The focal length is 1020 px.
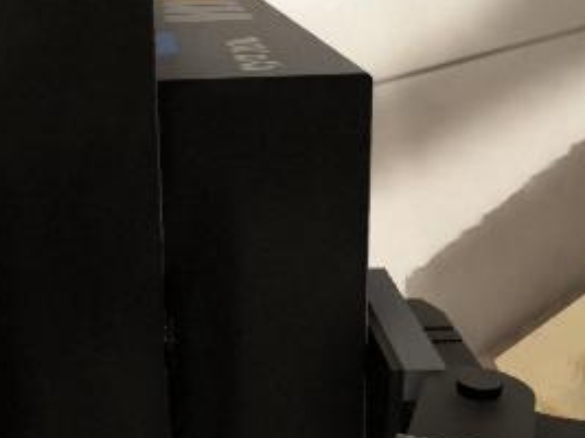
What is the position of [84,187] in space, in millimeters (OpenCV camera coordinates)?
(-25, -4, 119)

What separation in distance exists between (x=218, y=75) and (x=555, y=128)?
15.90 inches

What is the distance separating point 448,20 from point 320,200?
37.1 centimetres

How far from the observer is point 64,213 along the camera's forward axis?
12.0 cm

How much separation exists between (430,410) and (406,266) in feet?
1.330

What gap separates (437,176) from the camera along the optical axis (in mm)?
501

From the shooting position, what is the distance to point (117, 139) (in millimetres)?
118

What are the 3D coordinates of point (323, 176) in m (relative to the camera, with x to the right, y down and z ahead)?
(0.004, -0.005, 0.124)

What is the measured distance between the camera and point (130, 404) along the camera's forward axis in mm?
128

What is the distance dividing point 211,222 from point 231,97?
0.61 inches

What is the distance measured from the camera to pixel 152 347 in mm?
126

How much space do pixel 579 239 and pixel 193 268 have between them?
42.4cm

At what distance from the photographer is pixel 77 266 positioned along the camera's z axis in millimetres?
122

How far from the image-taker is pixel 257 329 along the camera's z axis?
0.129m

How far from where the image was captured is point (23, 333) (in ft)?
0.406

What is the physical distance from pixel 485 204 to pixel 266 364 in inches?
15.40

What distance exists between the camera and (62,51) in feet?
0.374

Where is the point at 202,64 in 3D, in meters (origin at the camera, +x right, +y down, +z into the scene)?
(-0.012, -0.020, 0.131)
